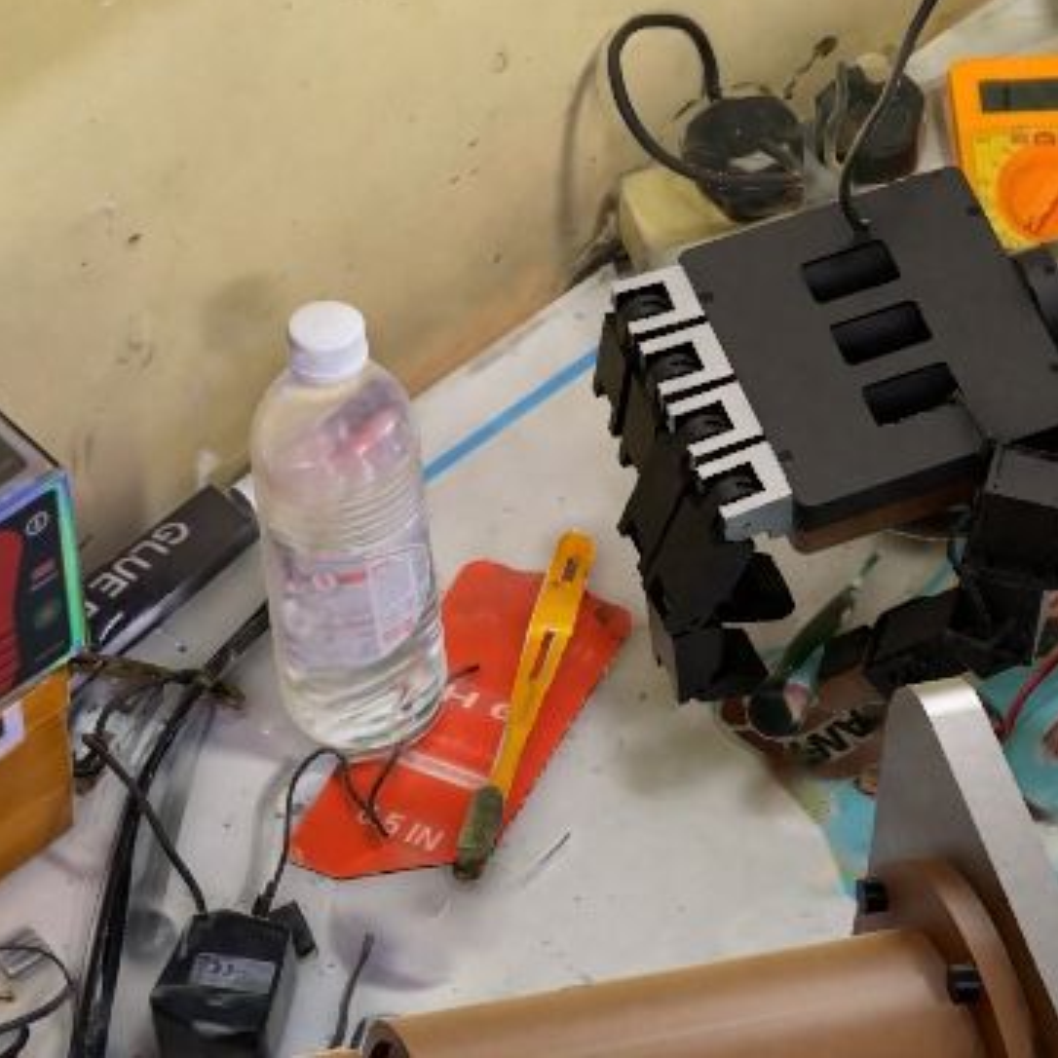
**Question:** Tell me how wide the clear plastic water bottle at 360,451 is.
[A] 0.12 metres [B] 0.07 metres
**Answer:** B

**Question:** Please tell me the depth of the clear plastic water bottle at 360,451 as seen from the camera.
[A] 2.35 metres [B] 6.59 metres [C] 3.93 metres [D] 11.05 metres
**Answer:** A

